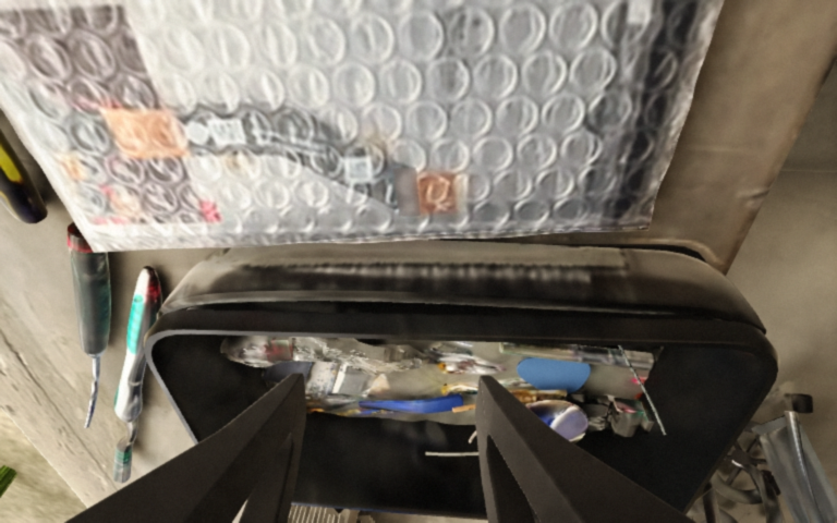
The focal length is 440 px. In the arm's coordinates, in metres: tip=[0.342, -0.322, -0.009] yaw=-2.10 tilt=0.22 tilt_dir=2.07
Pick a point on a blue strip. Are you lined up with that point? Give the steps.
Blue strip: pixel (416, 404)
Where the gripper would land: (401, 335)
Error right in the image ≈ 0.005 m
Error up in the image ≈ -0.077 m
Image right, in the arm's axes = (cos(yaw), sin(yaw)) = (cos(-2.10), sin(-2.10)) = (-0.505, -0.863)
Image up, in the arm's axes = (-sin(yaw), cos(yaw)) = (0.863, -0.505)
Move = error right × image right + error up × image up = 0.005 × (-0.505, -0.863) + (-0.077) × (0.863, -0.505) = (-0.069, 0.035) m
Target = tip + move = (0.342, -0.322) + (-0.069, 0.035) = (0.273, -0.287) m
Length of the move = √((-0.069)² + 0.035²) = 0.077 m
Lined up (within 0.02 m)? 0.077 ≥ 0.02, so no
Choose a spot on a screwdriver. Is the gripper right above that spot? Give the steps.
Screwdriver: pixel (89, 282)
Where the gripper would land: (401, 335)
Error right in the image ≈ -0.132 m
Error up in the image ≈ -0.024 m, after correcting for the viewing angle (in raw pixels, the point is above the landing spot)
Image right, in the arm's axes = (cos(yaw), sin(yaw)) = (cos(-2.10), sin(-2.10)) = (-0.505, -0.863)
Image up, in the arm's axes = (-sin(yaw), cos(yaw)) = (0.863, -0.505)
Move = error right × image right + error up × image up = -0.132 × (-0.505, -0.863) + (-0.024) × (0.863, -0.505) = (0.046, 0.126) m
Target = tip + move = (0.342, -0.322) + (0.046, 0.126) = (0.388, -0.196) m
Length of the move = √(0.046² + 0.126²) = 0.134 m
Lined up (within 0.02 m)? 0.134 ≥ 0.02, so no
